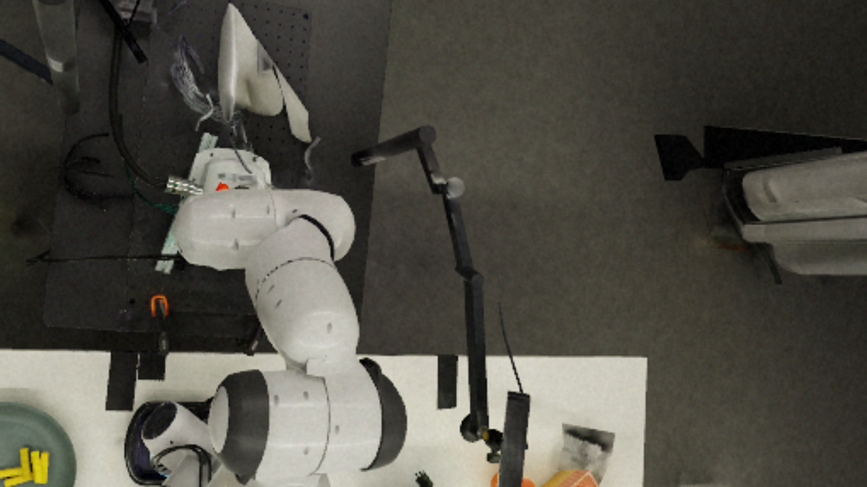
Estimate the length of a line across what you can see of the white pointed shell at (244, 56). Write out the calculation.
Actual size ≈ 19.6 cm
Edge pixels: (238, 10), (253, 112)
Apparent size = √((253 − 238)² + (112 − 10)²) = 103 px
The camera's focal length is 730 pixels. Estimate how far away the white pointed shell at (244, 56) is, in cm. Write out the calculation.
Depth = focal length × actual size / apparent size = 730 × 19.6 / 103 = 138.9 cm
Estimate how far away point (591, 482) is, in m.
1.59
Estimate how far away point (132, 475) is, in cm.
132.7
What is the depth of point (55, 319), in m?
1.31
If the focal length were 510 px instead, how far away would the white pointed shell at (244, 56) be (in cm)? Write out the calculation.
Depth = focal length × actual size / apparent size = 510 × 19.6 / 103 = 97.0 cm
